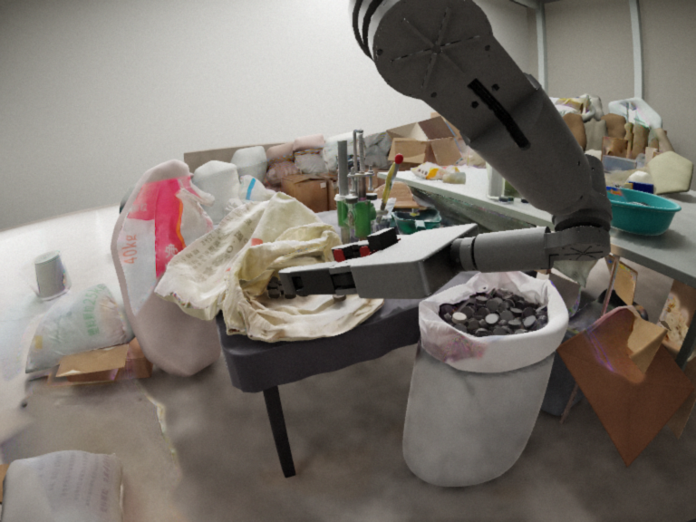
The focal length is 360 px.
| the green hand press seen at (352, 217) vs the snack bag seen at (430, 174) nearer | green hand press |
| the teal plastic basin seen at (662, 217) range from camera (cm) | 67.6 |
| point (263, 360)/point (423, 346) closer to camera | point (263, 360) |
| straight-line distance point (446, 295) to the snack bag seen at (430, 174) (cm) | 74.0 |
| front-most of point (372, 353), point (381, 246) | point (381, 246) |
| point (439, 477) depth (from camera) (cm) | 85.1 |
